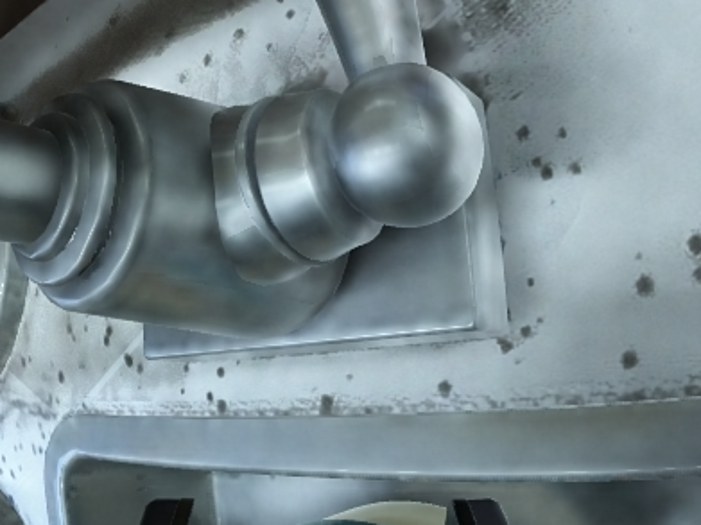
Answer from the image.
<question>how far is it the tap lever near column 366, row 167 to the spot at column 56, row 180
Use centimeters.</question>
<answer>Roughly 4 cm in a straight line.</answer>
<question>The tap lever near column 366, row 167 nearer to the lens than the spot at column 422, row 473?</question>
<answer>Yes.</answer>
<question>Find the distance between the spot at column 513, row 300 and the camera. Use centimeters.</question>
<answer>Somewhere near 13 cm.</answer>
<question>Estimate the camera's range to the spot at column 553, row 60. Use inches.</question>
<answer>The camera is 5 in from the spot at column 553, row 60.</answer>
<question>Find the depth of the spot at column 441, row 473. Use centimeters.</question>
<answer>I'd say 13 cm.</answer>
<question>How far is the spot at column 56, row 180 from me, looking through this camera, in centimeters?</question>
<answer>The spot at column 56, row 180 sits about 8 cm away.</answer>
